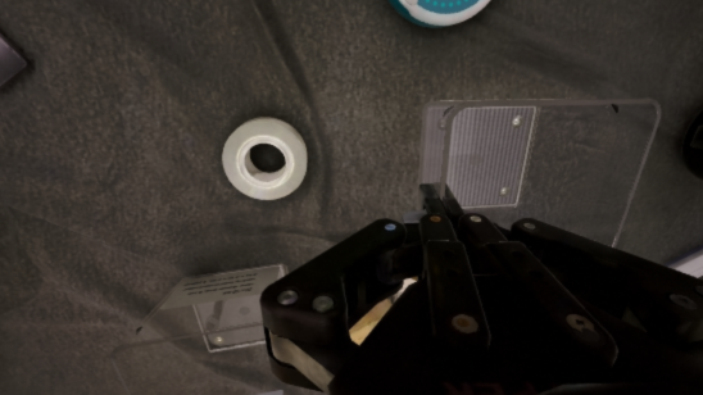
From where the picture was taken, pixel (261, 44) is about 20.0 cm away.
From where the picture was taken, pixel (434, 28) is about 21.1 cm away.
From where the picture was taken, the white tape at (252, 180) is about 21.8 cm away.
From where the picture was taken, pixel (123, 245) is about 24.0 cm away.
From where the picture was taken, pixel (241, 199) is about 24.1 cm away.
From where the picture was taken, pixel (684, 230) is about 30.6 cm away.
